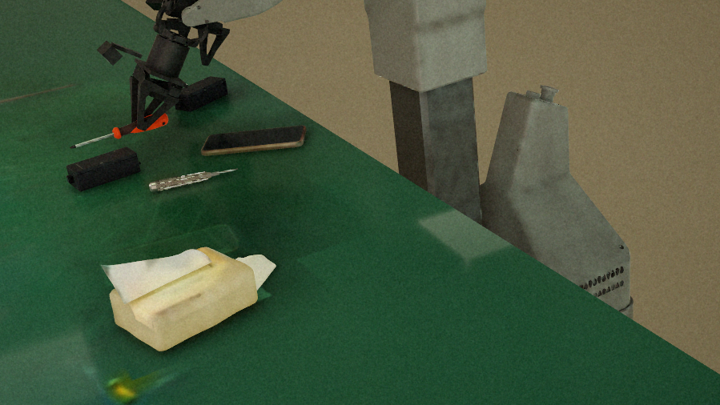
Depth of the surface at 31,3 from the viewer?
2.92 metres
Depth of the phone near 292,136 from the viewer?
1.62 metres
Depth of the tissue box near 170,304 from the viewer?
1.08 metres
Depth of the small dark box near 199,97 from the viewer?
1.84 metres
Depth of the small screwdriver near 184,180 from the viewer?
1.50 metres
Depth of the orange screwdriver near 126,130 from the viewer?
1.61 metres
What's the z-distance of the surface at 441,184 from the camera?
1.87 metres
